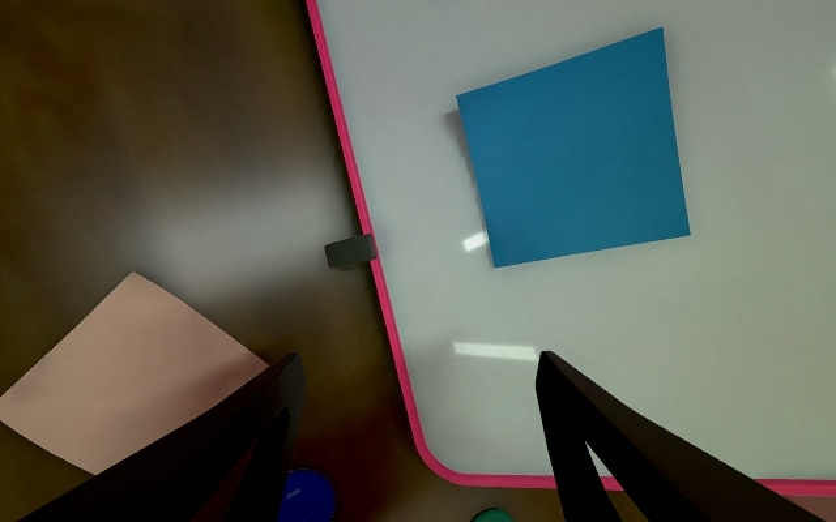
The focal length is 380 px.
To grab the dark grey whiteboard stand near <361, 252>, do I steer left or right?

left

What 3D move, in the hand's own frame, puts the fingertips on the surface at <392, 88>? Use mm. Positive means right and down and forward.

-13, -65, 111

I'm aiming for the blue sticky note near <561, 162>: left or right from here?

right

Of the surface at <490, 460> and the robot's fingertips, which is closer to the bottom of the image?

The surface at <490, 460>.

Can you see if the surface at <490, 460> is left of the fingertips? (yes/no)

No.

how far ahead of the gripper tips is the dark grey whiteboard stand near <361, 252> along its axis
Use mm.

74

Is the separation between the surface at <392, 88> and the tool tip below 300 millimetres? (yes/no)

Yes.

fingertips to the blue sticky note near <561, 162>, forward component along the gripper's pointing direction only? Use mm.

74

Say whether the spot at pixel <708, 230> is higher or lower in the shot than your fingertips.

Higher.

